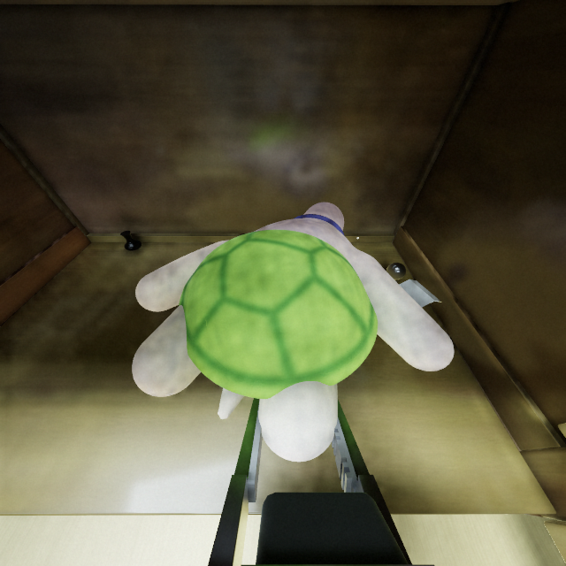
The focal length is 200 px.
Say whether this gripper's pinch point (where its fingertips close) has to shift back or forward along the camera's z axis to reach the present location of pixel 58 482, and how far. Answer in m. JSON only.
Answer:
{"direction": "forward", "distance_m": 0.032}

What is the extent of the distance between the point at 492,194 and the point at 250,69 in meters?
0.28

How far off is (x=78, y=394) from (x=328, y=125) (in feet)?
1.31

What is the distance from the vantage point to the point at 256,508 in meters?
0.15

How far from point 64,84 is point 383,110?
1.177 ft

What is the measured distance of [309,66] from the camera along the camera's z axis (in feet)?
0.70

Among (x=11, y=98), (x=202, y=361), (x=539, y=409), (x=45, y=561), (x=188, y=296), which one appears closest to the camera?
(x=202, y=361)

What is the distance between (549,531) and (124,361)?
379 millimetres

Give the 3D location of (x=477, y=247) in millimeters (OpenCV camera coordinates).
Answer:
(202, -37, 213)

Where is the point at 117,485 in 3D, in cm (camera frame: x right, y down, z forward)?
(-12.6, 15.4, 15.5)

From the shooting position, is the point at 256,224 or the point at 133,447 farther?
the point at 256,224

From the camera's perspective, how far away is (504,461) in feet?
0.54

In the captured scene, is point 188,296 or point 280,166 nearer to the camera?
point 188,296

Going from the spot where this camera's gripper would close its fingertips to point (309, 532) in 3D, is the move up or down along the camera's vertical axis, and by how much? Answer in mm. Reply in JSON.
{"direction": "up", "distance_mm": 33}

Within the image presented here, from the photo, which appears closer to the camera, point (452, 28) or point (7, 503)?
point (7, 503)

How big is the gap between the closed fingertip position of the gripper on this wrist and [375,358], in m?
0.14

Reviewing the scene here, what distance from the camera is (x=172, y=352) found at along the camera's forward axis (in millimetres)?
123

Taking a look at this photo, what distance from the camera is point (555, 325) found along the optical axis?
15.2cm

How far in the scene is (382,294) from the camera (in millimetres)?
150

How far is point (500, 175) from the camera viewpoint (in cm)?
19.0

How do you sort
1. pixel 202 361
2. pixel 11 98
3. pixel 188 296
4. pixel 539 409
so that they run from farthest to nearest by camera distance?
pixel 11 98 → pixel 539 409 → pixel 188 296 → pixel 202 361

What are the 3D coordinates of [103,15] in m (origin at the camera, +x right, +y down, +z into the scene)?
(-0.167, -0.249, 0.190)

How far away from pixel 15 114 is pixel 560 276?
22.19 inches

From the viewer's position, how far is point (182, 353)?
0.409 feet

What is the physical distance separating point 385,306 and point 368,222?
0.25 meters

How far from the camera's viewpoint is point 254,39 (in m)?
0.20

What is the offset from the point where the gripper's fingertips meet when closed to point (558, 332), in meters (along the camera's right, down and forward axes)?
(0.195, -0.038, 0.026)
